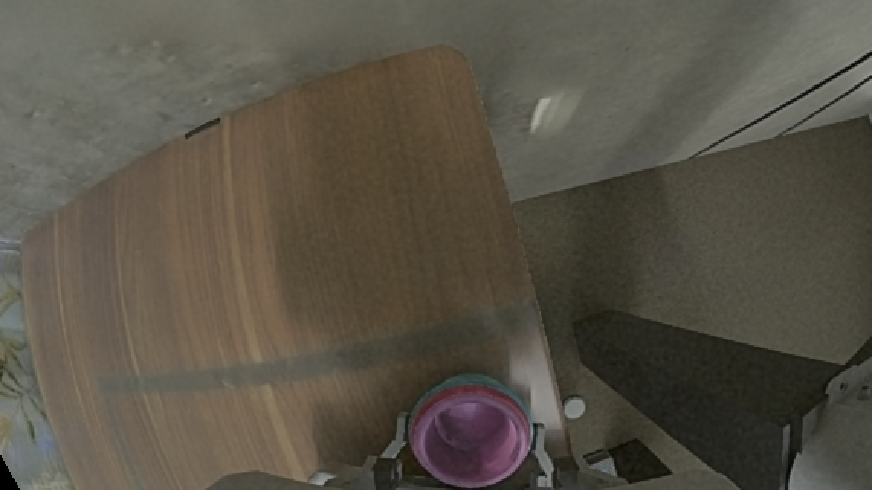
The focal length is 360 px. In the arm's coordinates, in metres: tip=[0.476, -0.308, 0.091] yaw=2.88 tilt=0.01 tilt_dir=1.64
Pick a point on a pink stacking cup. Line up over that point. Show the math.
Pink stacking cup: at (487, 388)
Where the gripper would land: (474, 419)
Gap right in the picture ≈ 0.008 m
Gap up in the picture ≈ 0.037 m
Picture right, in the arm's axes = (cos(yaw), sin(yaw)) = (cos(2.88), sin(2.88)) = (-0.966, 0.259)
Picture up, in the arm's axes = (-sin(yaw), cos(yaw)) = (-0.259, -0.966)
Move = gap right × picture right + gap up × picture up = 0.008 × (-0.966, 0.259) + 0.037 × (-0.259, -0.966) = (-0.017, -0.034) m
Target = tip + move = (0.476, -0.308) + (-0.017, -0.034) = (0.459, -0.342) m
Distance to move = √((-0.017)² + (-0.034)²) = 0.038 m
Lined up before the move (within 0.02 m)? 0.038 ≥ 0.02, so no
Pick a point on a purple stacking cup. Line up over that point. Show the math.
Purple stacking cup: at (454, 440)
Where the gripper would land: (474, 419)
Gap right in the picture ≈ -0.014 m
Gap up in the picture ≈ -0.015 m
Picture right, in the arm's axes = (cos(yaw), sin(yaw)) = (cos(2.88), sin(2.88)) = (-0.966, 0.259)
Picture up, in the arm's axes = (-sin(yaw), cos(yaw)) = (-0.259, -0.966)
Move = gap right × picture right + gap up × picture up = -0.014 × (-0.966, 0.259) + (-0.015) × (-0.259, -0.966) = (0.017, 0.011) m
Target = tip + move = (0.476, -0.308) + (0.017, 0.011) = (0.493, -0.297) m
Distance to move = √(0.017² + 0.011²) = 0.02025 m
Lined up before the move (within 0.02 m)? 0.02025 ≥ 0.02, so no
